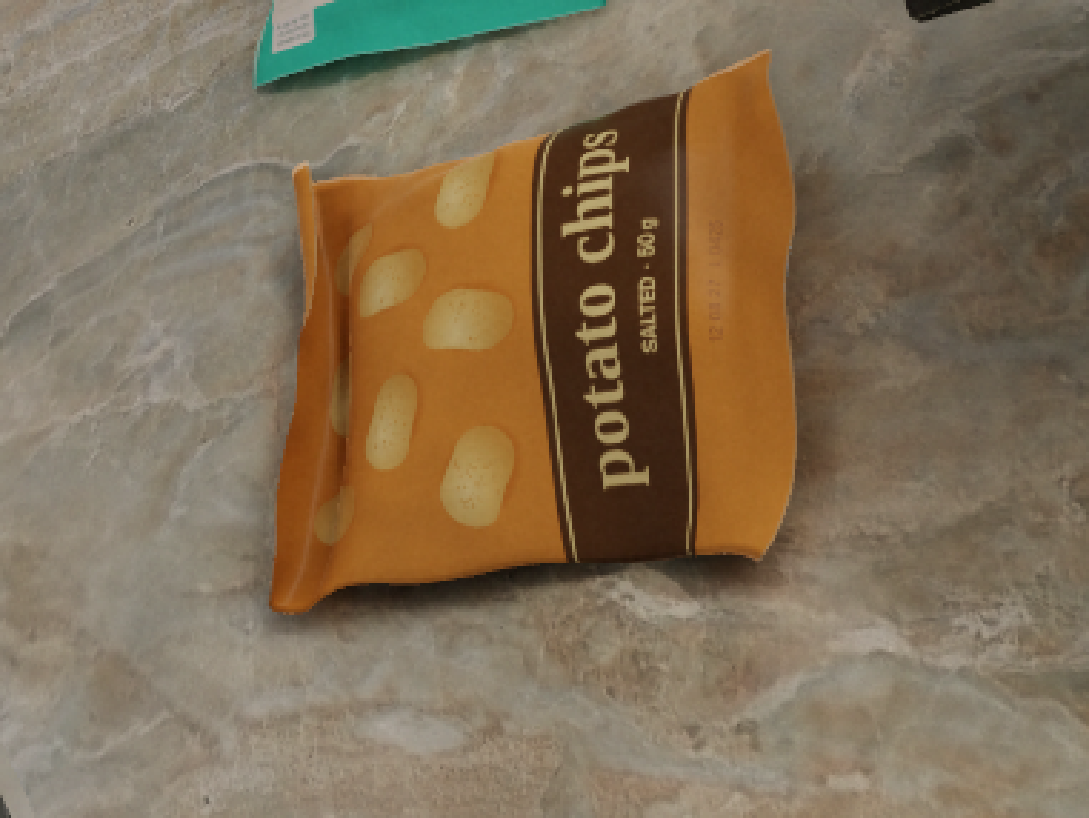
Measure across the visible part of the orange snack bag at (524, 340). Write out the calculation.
Physical size ~ 13.0 cm
Edges: (502, 146), (551, 562)
Size in pixels = sqrt((551 - 502)**2 + (562 - 146)**2) = 419 px
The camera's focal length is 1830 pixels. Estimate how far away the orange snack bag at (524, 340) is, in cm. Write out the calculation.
Depth = focal length * physical size / size in pixels = 1830 * 13.0 / 419 = 56.8 cm
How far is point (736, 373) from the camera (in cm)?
51.3
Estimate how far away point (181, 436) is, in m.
0.646
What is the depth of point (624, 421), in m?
0.528
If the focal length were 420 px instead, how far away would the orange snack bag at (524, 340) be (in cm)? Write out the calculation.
Depth = focal length * physical size / size in pixels = 420 * 13.0 / 419 = 13.0 cm
